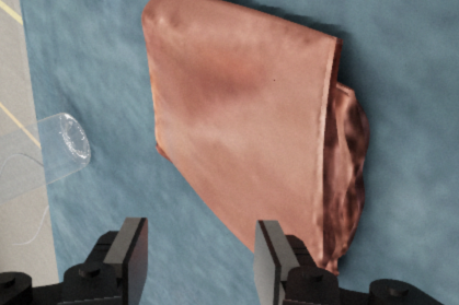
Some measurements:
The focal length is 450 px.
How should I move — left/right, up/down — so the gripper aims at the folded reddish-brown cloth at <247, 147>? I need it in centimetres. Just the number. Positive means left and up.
[-2.2, 2.1]
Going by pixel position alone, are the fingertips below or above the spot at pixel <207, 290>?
above
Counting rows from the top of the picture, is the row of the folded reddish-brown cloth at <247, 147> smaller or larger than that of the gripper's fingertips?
smaller
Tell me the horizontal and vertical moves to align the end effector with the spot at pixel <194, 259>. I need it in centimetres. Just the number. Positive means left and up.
[0.6, -9.6]
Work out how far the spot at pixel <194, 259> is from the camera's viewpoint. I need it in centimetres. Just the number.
35.9
